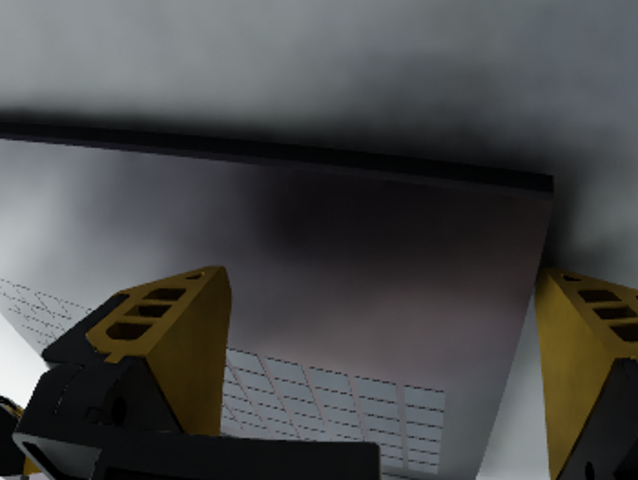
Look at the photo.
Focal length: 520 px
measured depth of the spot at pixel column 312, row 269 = 17 cm
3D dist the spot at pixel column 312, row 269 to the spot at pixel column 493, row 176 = 7 cm
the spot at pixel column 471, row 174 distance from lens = 13 cm
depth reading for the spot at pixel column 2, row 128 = 18 cm
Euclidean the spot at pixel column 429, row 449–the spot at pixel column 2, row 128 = 25 cm
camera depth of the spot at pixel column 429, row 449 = 26 cm
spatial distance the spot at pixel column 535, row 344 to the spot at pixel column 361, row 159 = 10 cm
